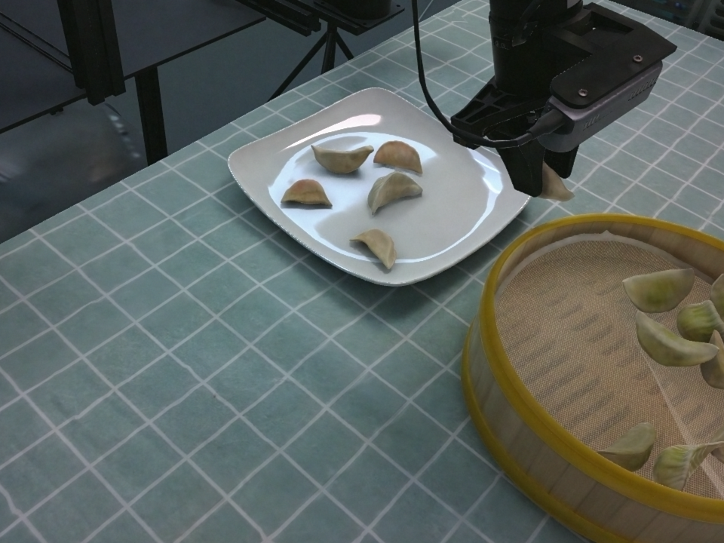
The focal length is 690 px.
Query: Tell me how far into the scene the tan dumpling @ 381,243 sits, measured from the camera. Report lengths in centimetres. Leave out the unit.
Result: 58.7
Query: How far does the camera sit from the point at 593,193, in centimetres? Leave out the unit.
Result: 69.9
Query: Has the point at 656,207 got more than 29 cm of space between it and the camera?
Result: yes
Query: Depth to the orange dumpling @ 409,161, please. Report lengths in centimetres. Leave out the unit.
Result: 67.6
